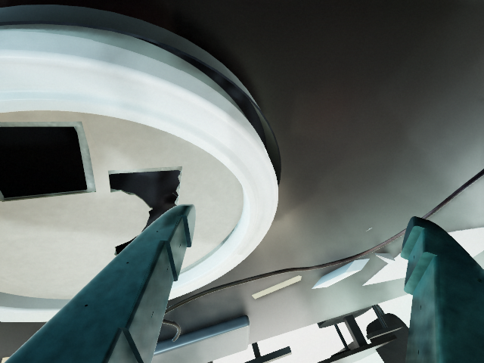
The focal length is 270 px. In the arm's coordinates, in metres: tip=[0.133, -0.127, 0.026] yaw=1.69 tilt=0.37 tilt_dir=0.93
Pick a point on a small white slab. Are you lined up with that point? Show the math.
Small white slab: at (322, 282)
Going straight down, the gripper lands at: (218, 139)
Offset right in the image ≈ 0.123 m
Offset up in the image ≈ -0.280 m
Image right, in the arm's axes = (cos(yaw), sin(yaw)) = (cos(1.69), sin(1.69)) = (-0.119, 0.993)
Image up, in the arm's axes = (-sin(yaw), cos(yaw)) = (-0.993, -0.119)
Move = offset right × image right + offset up × image up = 0.123 × (-0.119, 0.993) + (-0.280) × (-0.993, -0.119) = (0.263, 0.155) m
Goal = tip + move = (0.133, -0.127) + (0.263, 0.155) = (0.396, 0.028) m
Distance to move = √(0.263² + 0.155²) = 0.305 m
Lined up (within 0.02 m)? 0.305 ≥ 0.02, so no
